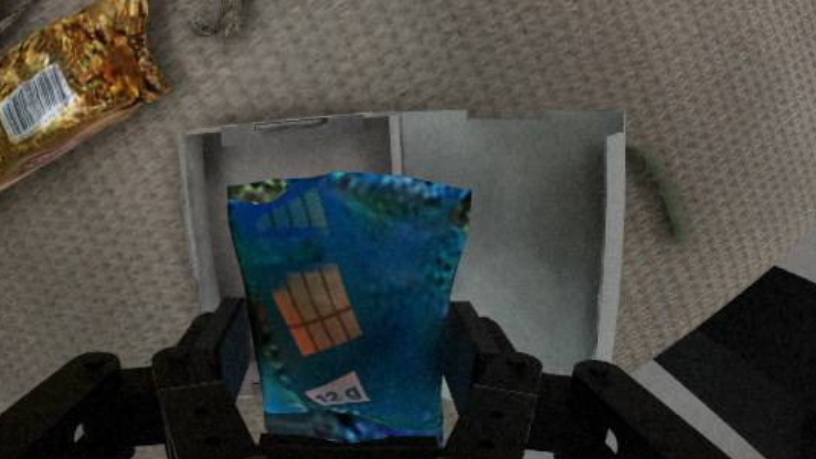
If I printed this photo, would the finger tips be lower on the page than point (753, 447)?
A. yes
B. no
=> B
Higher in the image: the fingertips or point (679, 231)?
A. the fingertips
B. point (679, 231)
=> B
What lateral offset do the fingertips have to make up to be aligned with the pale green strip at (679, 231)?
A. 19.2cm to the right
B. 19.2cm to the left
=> A
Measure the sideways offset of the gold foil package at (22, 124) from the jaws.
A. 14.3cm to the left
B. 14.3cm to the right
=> A
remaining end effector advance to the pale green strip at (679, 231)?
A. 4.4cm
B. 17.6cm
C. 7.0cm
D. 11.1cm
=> D
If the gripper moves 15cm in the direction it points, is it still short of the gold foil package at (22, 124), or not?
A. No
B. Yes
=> A
